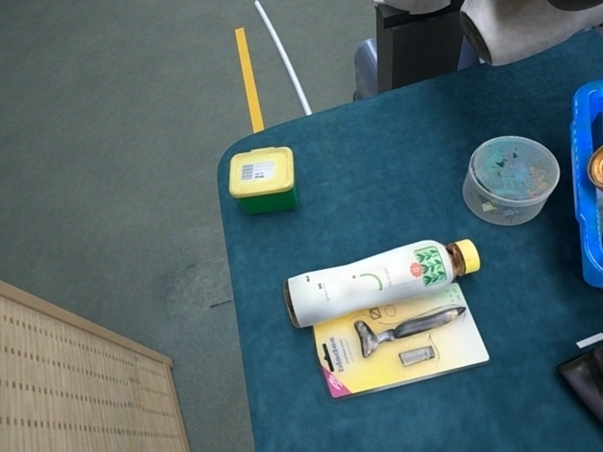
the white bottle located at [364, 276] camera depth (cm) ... 47
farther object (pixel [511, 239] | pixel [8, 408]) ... pixel [8, 408]
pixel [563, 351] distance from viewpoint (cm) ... 45
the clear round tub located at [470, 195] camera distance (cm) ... 54
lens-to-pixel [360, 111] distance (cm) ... 68
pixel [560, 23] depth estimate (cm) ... 42
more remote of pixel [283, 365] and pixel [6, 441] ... pixel [6, 441]
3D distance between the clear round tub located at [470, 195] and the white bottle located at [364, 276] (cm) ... 19
